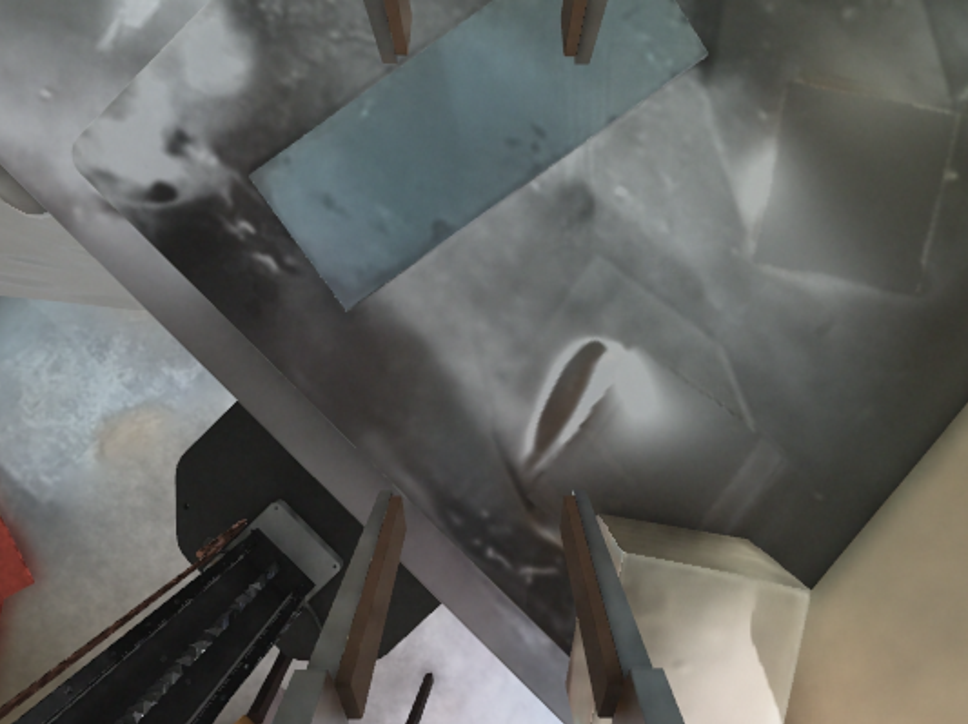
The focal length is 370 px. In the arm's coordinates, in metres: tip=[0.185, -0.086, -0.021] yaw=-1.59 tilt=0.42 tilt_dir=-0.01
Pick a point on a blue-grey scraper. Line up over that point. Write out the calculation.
Blue-grey scraper: at (442, 162)
Going straight down, the gripper lands at: (485, 455)
Error right in the image ≈ -0.019 m
Error up in the image ≈ 0.132 m
Image right, in the arm's axes = (cos(yaw), sin(yaw)) = (cos(-1.59), sin(-1.59)) = (-0.019, -1.000)
Image up, in the arm's axes = (-sin(yaw), cos(yaw)) = (1.000, -0.019)
Move = error right × image right + error up × image up = -0.019 × (-0.019, -1.000) + 0.132 × (1.000, -0.019) = (0.132, 0.016) m
New position = tip + move = (0.185, -0.086) + (0.132, 0.016) = (0.317, -0.070) m
Length of the move = √(0.132² + 0.016²) = 0.133 m
Lined up already (within 0.02 m)? 0.133 ≥ 0.02, so no
